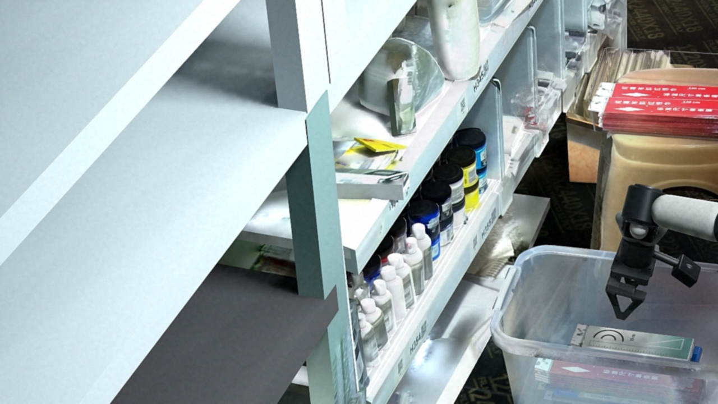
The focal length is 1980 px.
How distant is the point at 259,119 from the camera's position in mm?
2718

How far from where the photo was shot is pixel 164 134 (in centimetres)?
270.4

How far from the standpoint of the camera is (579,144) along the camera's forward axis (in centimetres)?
414.7

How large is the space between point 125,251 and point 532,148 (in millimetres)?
1456

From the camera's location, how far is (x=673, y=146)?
3.466 m

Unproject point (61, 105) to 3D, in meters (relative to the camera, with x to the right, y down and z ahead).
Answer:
(-0.331, -0.107, 2.199)

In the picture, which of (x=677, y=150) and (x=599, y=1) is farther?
(x=599, y=1)

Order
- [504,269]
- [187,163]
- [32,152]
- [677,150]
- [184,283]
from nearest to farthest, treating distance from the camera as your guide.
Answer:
[32,152]
[184,283]
[187,163]
[677,150]
[504,269]

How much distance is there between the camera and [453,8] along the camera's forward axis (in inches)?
129.68

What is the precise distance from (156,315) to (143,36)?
1.111 feet

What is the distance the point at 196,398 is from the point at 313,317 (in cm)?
23.1

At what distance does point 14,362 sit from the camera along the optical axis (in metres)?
2.311

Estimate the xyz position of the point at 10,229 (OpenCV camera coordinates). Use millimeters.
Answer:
(-359, 28, 2044)

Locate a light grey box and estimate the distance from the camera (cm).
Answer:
(357, 178), 310.5 cm

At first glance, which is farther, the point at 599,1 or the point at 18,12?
the point at 599,1

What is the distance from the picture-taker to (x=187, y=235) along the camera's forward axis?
98.35 inches

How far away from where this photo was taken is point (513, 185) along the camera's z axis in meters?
3.706

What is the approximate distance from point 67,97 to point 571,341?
157.1 cm
